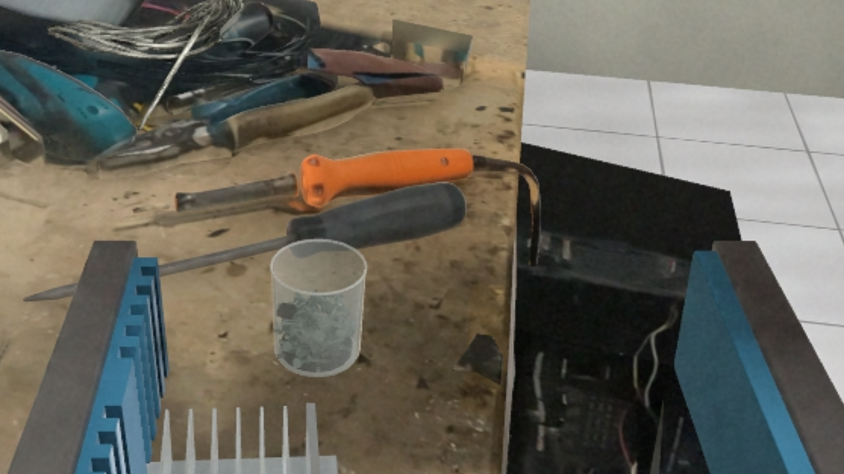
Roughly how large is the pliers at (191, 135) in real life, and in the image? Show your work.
Physical span ~ 19.5 cm
Opposite edges: (95, 163), (364, 86)
Span in pixels = sqrt((364 - 95)**2 + (163 - 86)**2) = 280 px
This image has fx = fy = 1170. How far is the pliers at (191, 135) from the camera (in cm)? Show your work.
Distance from the camera = focal length * physical span / span in pixels = 1170 * 19.5 / 280 = 81.5 cm
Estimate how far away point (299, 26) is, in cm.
92.2
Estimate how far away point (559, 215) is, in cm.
177.6
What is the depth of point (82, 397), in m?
0.135
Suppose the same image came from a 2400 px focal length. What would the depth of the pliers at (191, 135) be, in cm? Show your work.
Distance from the camera = focal length * physical span / span in pixels = 2400 * 19.5 / 280 = 167.1 cm
